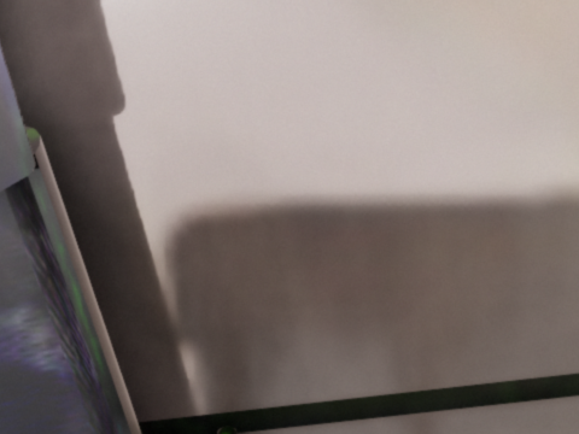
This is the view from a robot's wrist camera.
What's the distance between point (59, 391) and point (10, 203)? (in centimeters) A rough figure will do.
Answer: approx. 3 centimeters
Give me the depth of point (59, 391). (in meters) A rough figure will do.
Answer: approx. 0.12 meters
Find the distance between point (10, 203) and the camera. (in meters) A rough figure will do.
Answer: approx. 0.11 meters
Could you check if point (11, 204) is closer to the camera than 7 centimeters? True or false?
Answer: false
